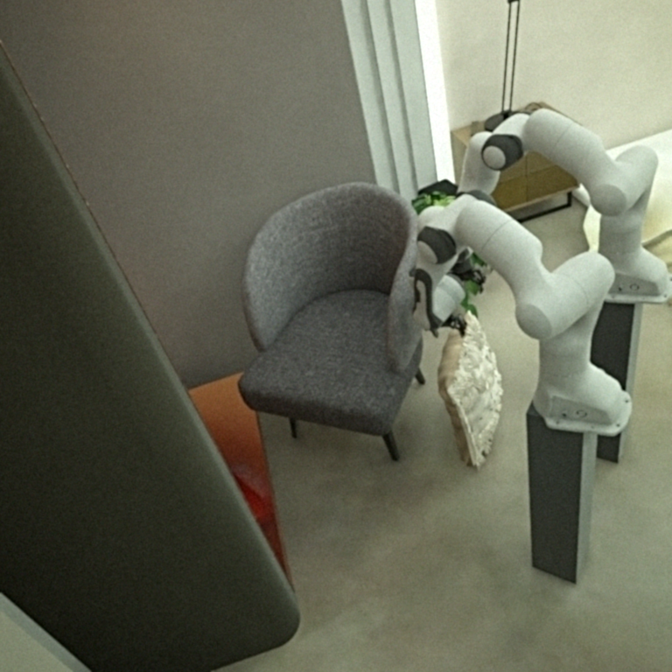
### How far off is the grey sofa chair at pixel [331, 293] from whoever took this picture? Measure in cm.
Roughly 262 centimetres.

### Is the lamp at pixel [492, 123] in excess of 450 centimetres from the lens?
no

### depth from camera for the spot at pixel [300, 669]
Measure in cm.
Close to 194 centimetres.

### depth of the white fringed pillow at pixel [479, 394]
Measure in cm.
Maybe 221 centimetres.

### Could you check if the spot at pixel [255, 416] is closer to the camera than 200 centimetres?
no

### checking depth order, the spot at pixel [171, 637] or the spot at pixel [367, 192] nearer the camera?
The spot at pixel [171, 637] sits closer.

